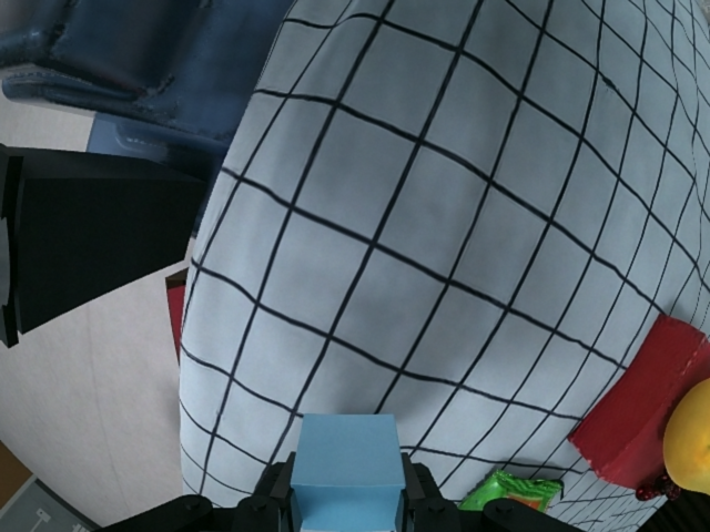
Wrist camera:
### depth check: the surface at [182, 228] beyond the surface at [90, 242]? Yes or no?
Yes

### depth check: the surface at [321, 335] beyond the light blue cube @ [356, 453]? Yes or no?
Yes

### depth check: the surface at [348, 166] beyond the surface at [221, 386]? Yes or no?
No

